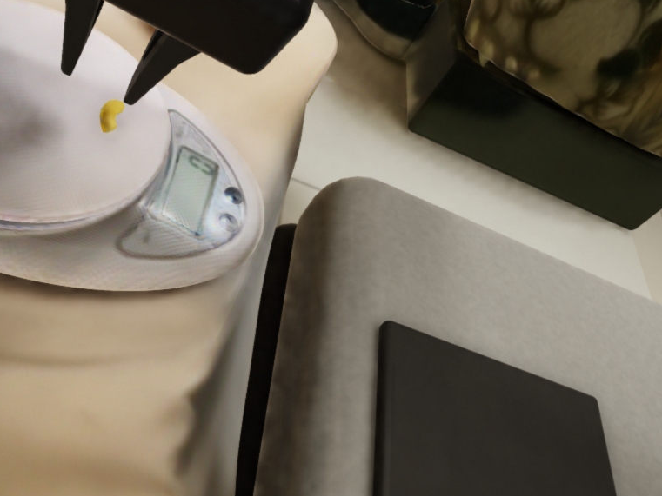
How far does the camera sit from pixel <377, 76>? about 0.892 m
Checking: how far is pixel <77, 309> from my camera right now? about 0.244 m
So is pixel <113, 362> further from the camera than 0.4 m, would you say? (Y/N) N
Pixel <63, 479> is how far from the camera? about 0.210 m
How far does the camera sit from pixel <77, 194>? about 0.235 m
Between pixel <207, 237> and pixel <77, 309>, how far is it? about 0.053 m
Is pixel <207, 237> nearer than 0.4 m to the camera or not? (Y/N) Y
